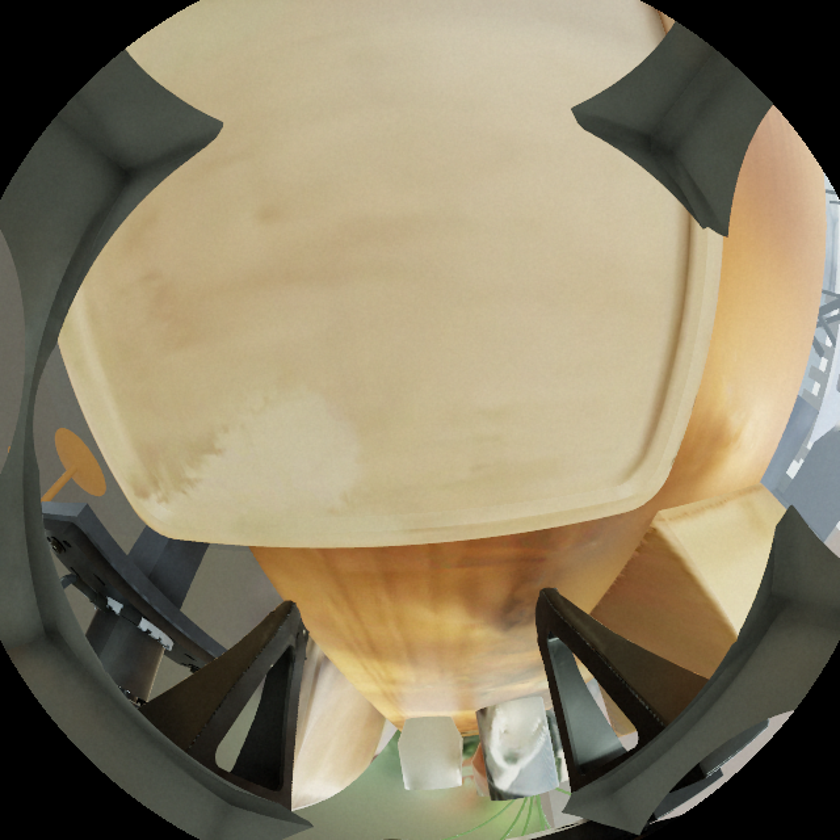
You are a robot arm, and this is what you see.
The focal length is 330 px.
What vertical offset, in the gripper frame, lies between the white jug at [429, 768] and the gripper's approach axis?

down 17.1 in

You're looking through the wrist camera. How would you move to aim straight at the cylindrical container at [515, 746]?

right 4.8 in / down 15.2 in

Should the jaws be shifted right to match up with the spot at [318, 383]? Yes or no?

no

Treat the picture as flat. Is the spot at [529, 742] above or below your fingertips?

below

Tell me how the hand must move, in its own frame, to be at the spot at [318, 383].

left 0.9 in / up 2.7 in / forward 0.4 in

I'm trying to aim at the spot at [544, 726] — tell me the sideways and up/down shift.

right 6.7 in / down 15.5 in

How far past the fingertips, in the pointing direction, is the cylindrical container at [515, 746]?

1.3 in

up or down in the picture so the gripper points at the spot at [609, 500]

up

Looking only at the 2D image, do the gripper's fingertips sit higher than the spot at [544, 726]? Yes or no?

yes

